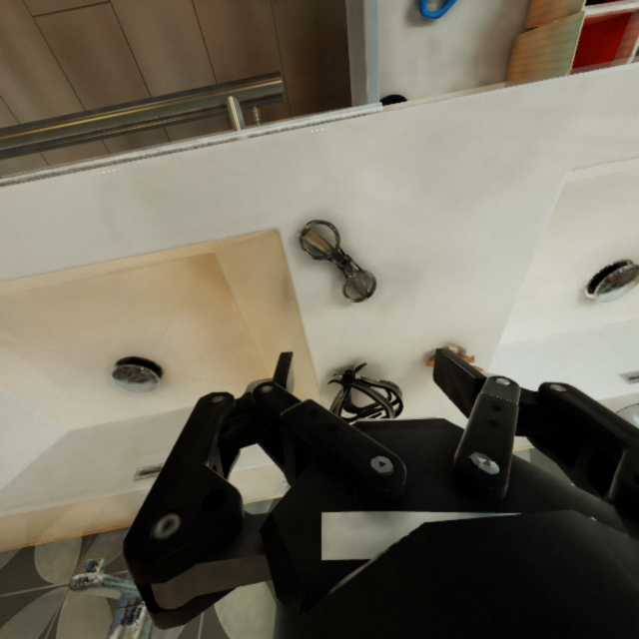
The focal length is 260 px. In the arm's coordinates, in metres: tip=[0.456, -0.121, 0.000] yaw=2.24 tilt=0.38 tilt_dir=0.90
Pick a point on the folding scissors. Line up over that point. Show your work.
Folding scissors: at (347, 266)
Where the gripper would land: (342, 301)
Error right in the image ≈ 0.001 m
Error up in the image ≈ 0.035 m
Image right, in the arm's axes = (cos(yaw), sin(yaw)) = (cos(2.24), sin(2.24)) = (-0.620, 0.784)
Image up, in the arm's axes = (-sin(yaw), cos(yaw)) = (-0.784, -0.620)
Move = error right × image right + error up × image up = 0.001 × (-0.620, 0.784) + 0.035 × (-0.784, -0.620) = (-0.028, -0.021) m
Goal = tip + move = (0.456, -0.121) + (-0.028, -0.021) = (0.428, -0.142) m
Length of the move = √((-0.028)² + (-0.021)²) = 0.035 m
Already lined up (within 0.02 m)? 0.035 ≥ 0.02, so no
